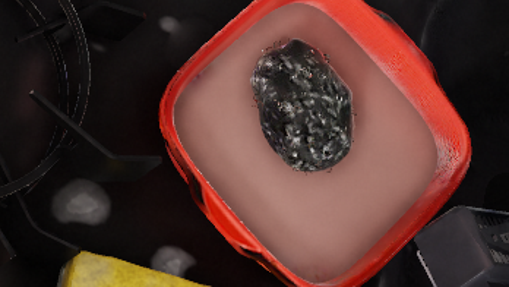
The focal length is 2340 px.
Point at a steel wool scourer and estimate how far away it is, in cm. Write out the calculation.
Pixel: (319, 119)
Edges: (288, 42), (323, 171)
Apparent size = sqrt((323 - 288)^2 + (171 - 42)^2) = 134 px
True size ≈ 6.6 cm
Depth = focal length * true size / apparent size = 2340 * 6.6 / 134 = 115.3 cm
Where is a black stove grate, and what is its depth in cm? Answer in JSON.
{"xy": [122, 170], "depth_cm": 110.3}
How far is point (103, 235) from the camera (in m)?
1.149
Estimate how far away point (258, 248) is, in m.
1.129
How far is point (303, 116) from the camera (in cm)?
115.7
